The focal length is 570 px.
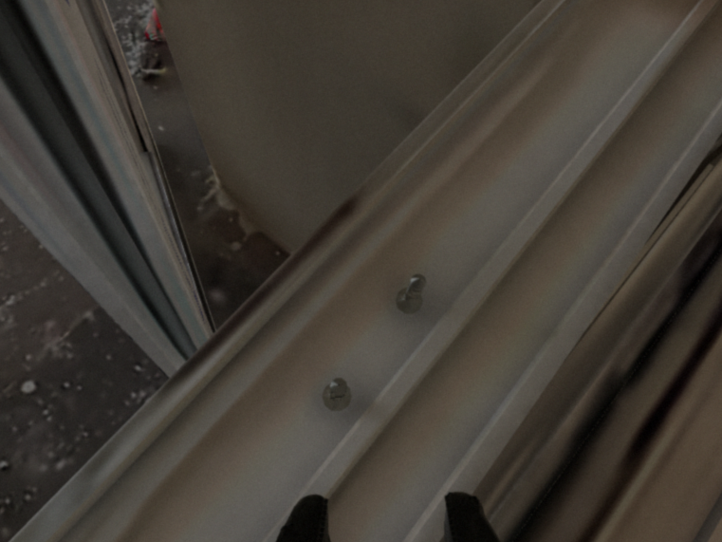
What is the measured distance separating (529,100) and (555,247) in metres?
0.05

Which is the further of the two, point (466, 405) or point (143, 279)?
point (143, 279)

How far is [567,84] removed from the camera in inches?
7.45

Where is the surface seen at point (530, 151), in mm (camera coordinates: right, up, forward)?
(55, 38, 179)

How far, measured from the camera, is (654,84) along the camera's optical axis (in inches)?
7.47

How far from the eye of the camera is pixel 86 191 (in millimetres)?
195

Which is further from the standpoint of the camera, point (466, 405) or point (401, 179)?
point (401, 179)

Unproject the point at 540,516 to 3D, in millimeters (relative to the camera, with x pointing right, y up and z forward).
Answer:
(45, -61, 140)

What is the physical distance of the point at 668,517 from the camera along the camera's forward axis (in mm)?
142

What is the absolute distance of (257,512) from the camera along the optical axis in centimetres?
13.9

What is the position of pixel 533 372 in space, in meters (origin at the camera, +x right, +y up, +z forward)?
(0.047, -0.027, 0.151)

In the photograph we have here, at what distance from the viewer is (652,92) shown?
19.1 cm

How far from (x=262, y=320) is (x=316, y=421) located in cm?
3.0

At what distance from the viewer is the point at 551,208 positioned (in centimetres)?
16.9

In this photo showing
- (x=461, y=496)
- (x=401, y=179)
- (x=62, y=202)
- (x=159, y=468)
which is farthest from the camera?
(x=62, y=202)

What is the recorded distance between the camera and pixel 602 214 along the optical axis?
0.17 metres

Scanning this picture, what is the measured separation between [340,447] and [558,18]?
16.4 centimetres

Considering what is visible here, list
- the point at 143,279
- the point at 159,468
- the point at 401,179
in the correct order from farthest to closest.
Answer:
the point at 143,279, the point at 401,179, the point at 159,468

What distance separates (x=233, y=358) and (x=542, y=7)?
15.8 cm

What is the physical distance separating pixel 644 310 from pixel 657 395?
0.02 m

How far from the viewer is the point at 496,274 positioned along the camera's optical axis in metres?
0.16

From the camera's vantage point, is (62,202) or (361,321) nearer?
(361,321)

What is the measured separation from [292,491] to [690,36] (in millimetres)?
200
